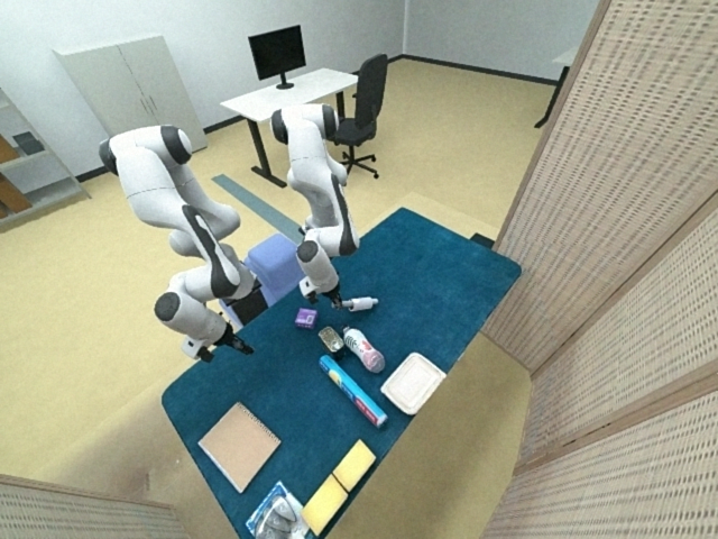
Depth estimate for the long blue roll package seen at (328, 364), please.
1042 millimeters

Estimate the camera's range to the strawberry drink bottle seen at (353, 335).
1083 millimeters

What depth does the camera see the point at (177, 248) at?
1013 millimeters

Which is nearest the camera out of the brown spiral notebook seen at (237, 442) and the point at (121, 174)?
the point at (121, 174)

The point at (140, 158) is how far from the camera?
715 millimeters

The yellow sponge seen at (356, 459) is how far from the camera?
862 millimeters

Work out how far the point at (227, 418) is from the camera's viewpoint.
972 millimeters

